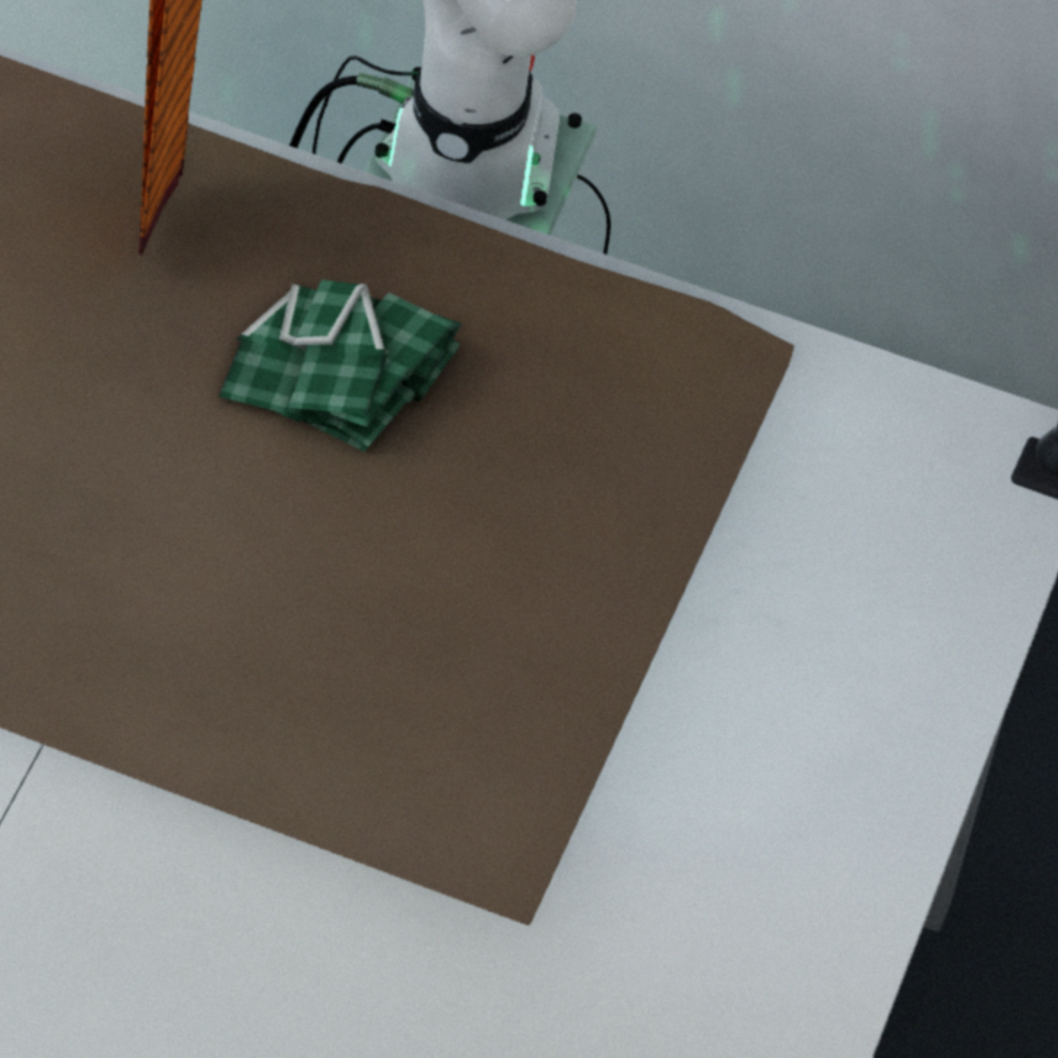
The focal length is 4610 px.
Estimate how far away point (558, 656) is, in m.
4.291
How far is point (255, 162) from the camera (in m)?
4.690
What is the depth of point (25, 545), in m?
4.309
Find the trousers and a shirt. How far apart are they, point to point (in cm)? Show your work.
Trousers: pixel (165, 51), depth: about 437.3 cm
Shirt: pixel (326, 333), depth: about 448.2 cm
Offset in the image plane: about 30.5 cm
Depth offset = 448.2 - 437.3 = 10.9 cm
Straight-line distance = sqrt(offset in the image plane^2 + depth offset^2) = sqrt(30.5^2 + 10.9^2) = 32.4 cm
